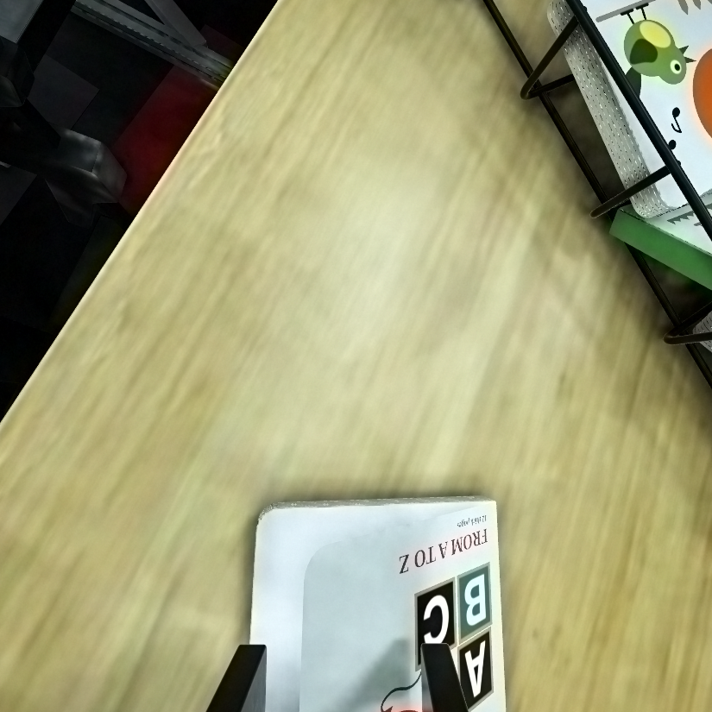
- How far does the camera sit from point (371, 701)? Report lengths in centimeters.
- Point (371, 701) sits about 11.2 centimeters away.
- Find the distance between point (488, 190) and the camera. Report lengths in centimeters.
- 19.0 centimeters or so.
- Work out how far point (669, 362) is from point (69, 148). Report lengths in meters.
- Roughly 0.344 meters.
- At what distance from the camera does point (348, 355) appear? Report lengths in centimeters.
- Close to 16.8 centimeters.
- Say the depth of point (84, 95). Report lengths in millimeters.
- Point (84, 95) sits about 888 millimeters away.
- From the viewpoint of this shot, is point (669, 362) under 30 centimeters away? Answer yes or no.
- Yes.
